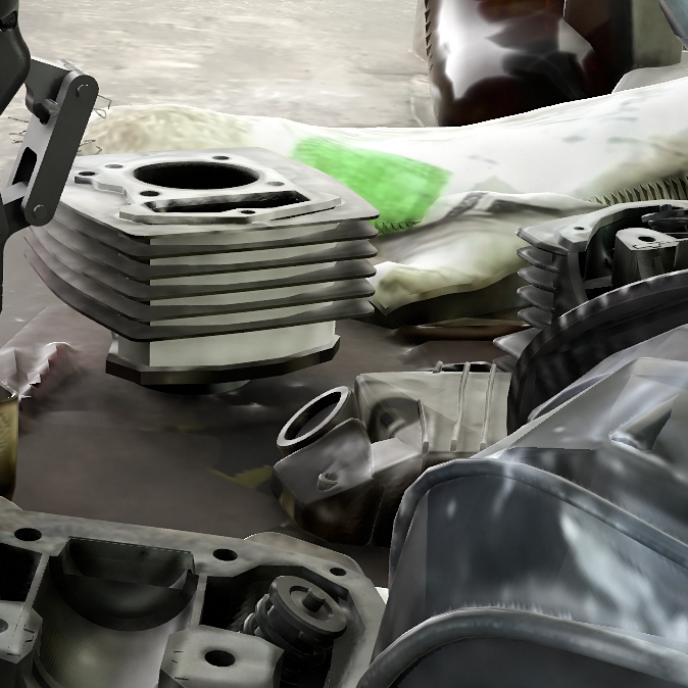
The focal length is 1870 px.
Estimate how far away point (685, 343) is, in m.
0.370
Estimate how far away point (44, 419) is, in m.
0.831
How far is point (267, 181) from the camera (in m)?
0.851
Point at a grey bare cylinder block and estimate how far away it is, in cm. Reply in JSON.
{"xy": [209, 293], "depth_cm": 78.8}
